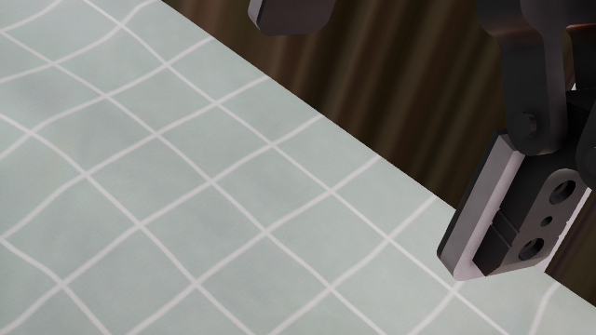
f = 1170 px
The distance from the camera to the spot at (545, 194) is 23.0 cm.
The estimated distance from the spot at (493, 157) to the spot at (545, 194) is 1.2 cm.
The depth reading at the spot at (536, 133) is 22.0 cm.
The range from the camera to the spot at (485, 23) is 22.2 cm.
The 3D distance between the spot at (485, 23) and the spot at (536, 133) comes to 2.3 cm.
